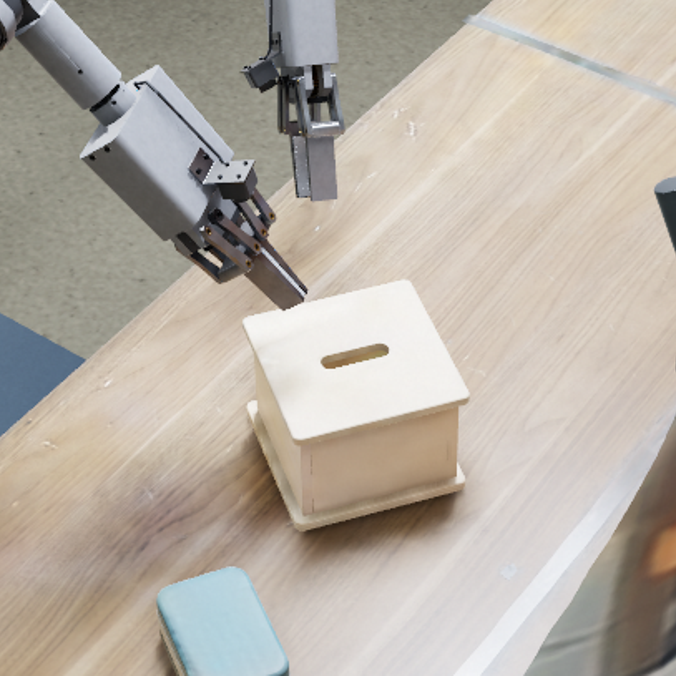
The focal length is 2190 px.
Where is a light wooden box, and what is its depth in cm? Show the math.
Pixel: (319, 455)
Edge pixels: (331, 297), (386, 509)
Size in pixels = sqrt((386 - 331)^2 + (509 - 297)^2) = 219 px
True size: about 18.4 cm
Depth = focal length * true size / size in pixels = 2190 * 18.4 / 219 = 184.0 cm
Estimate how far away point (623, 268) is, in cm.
202.3
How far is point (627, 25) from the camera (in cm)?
229.7
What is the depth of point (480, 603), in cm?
173.9
